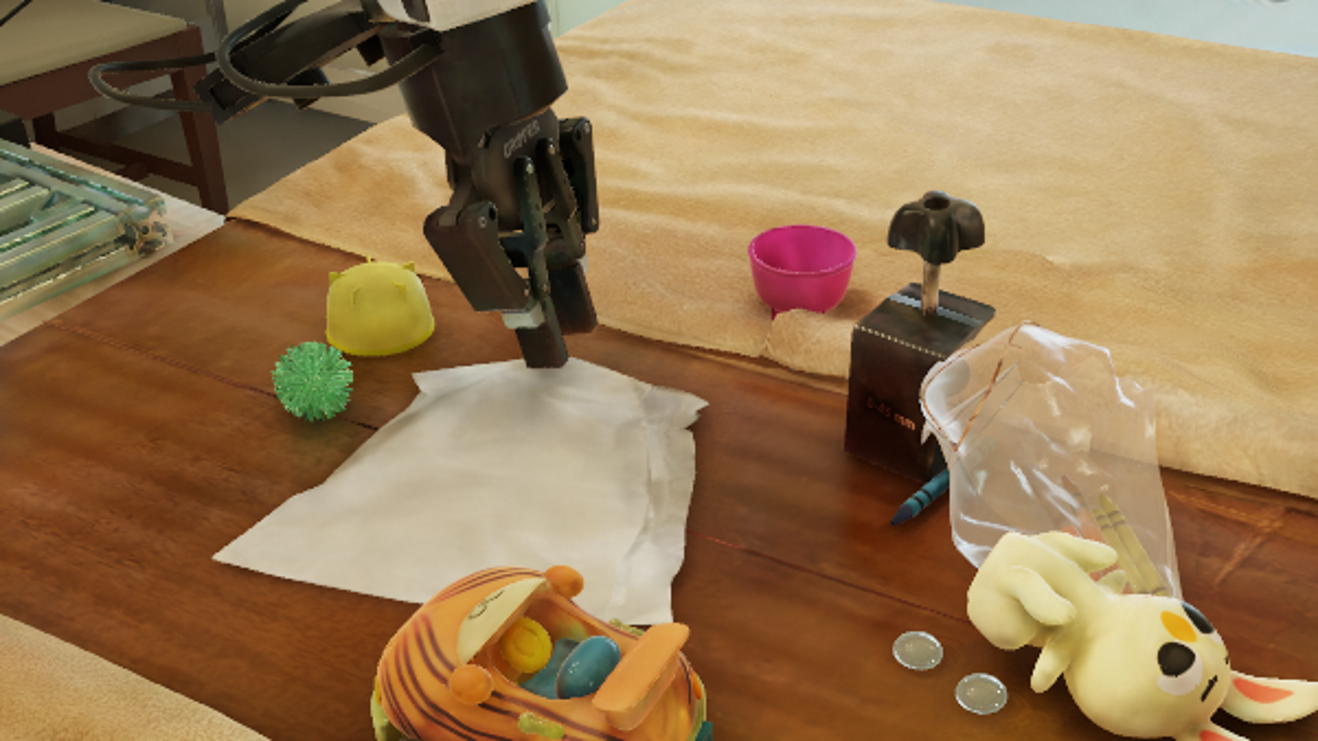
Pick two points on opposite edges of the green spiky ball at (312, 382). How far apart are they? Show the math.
Real size ≈ 3.9 cm
Opposite edges: (312, 342), (312, 420)
Size in pixels = 420 - 342 = 78 px
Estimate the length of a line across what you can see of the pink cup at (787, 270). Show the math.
Real size ≈ 5.4 cm
Opposite edges: (752, 275), (852, 262)
Size in pixels = sqrt((852 - 752)^2 + (275 - 262)^2) = 101 px
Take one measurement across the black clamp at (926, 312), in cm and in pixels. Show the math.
Real size ≈ 13.1 cm
Opposite edges: (878, 464), (962, 200)
Size in pixels = sqrt((962 - 878)^2 + (464 - 200)^2) = 277 px
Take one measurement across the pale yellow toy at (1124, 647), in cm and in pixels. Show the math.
Real size ≈ 11.9 cm
Opposite edges: (980, 570), (1266, 723)
Size in pixels = sqrt((1266 - 980)^2 + (723 - 570)^2) = 324 px
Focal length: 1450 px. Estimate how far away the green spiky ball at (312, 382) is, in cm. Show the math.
Depth = focal length * real size / size in pixels = 1450 * 3.9 / 78 = 72.5 cm
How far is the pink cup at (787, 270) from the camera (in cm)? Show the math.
Depth = focal length * real size / size in pixels = 1450 * 5.4 / 101 = 77.5 cm
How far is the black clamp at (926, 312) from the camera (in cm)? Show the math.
Depth = focal length * real size / size in pixels = 1450 * 13.1 / 277 = 68.6 cm
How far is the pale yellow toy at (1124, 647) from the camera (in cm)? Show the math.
Depth = focal length * real size / size in pixels = 1450 * 11.9 / 324 = 53.3 cm
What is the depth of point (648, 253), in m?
0.86
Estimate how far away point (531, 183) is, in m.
0.68
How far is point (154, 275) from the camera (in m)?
0.86
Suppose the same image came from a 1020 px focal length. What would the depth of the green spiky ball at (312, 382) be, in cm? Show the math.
Depth = focal length * real size / size in pixels = 1020 * 3.9 / 78 = 51.0 cm
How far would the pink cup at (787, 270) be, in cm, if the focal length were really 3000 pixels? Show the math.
Depth = focal length * real size / size in pixels = 3000 * 5.4 / 101 = 160.4 cm
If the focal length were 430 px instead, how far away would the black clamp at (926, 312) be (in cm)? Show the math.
Depth = focal length * real size / size in pixels = 430 * 13.1 / 277 = 20.3 cm
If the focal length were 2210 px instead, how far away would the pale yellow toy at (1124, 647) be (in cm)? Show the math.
Depth = focal length * real size / size in pixels = 2210 * 11.9 / 324 = 81.2 cm
